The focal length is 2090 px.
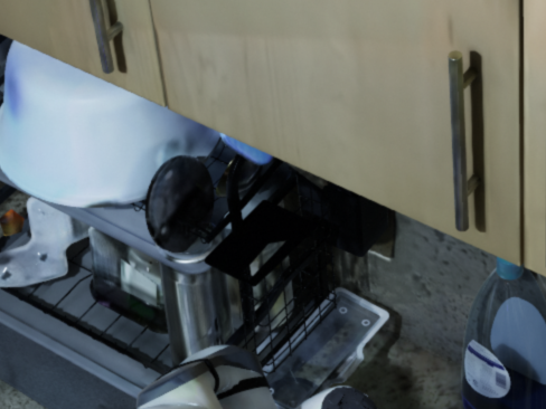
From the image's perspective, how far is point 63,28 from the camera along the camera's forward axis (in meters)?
2.08

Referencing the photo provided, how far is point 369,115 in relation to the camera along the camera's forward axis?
1.86 meters

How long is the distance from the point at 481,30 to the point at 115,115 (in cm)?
68.3

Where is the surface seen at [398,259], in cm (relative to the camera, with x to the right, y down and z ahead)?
(14.9, 6.6, 249.7)

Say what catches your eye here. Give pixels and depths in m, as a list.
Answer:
- dish soap bottle (495, 365): 2.382 m

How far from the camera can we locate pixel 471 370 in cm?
242.0

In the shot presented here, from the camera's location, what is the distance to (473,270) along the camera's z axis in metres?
2.42

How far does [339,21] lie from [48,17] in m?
0.40

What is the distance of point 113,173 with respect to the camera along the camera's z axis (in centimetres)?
232.4

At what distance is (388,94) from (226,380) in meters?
0.37

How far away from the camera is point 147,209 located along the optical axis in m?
2.28

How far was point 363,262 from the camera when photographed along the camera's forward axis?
100.21 inches

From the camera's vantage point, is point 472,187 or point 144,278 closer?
point 472,187

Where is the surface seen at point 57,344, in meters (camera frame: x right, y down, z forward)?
(-0.264, 0.172, 2.559)

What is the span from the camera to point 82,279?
2609mm

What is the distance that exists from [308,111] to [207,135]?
482 mm
